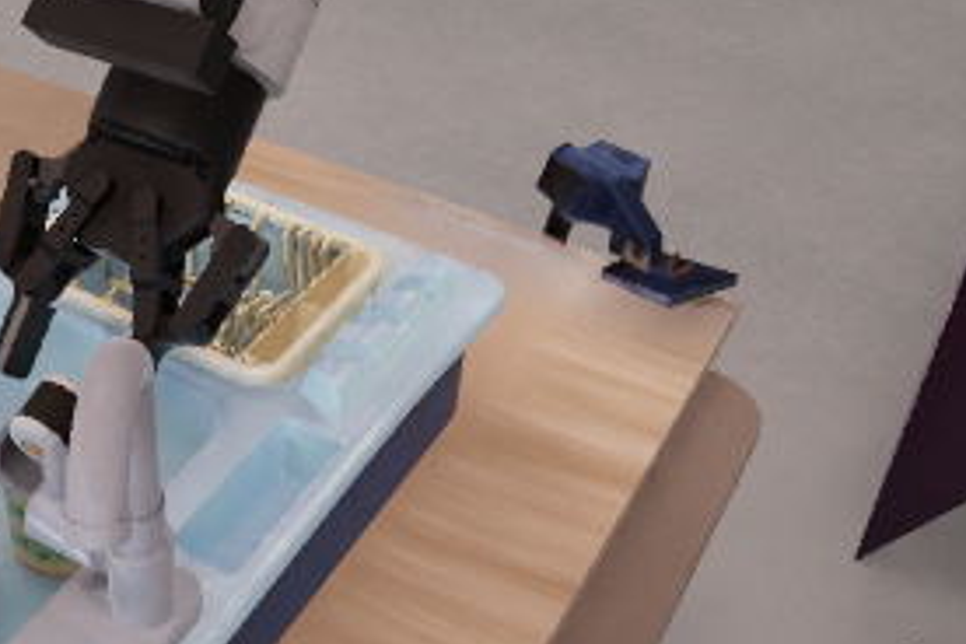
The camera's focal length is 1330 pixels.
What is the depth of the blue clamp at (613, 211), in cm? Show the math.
True span ≈ 14.2 cm
Edges: (546, 164), (725, 290)
Span in the image = √((725 - 546)² + (290 - 164)²) = 219 px
Depth = focal length · true span / span in the image = 1330 · 14.2 / 219 = 86.2 cm
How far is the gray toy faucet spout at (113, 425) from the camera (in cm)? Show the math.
True span ≈ 7.2 cm
Edges: (113, 336), (113, 549)
Span in the image = 549 - 336 = 213 px
Depth = focal length · true span / span in the image = 1330 · 7.2 / 213 = 45.0 cm
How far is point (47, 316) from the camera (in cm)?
63.6
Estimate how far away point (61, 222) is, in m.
0.62
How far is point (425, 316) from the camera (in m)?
0.70
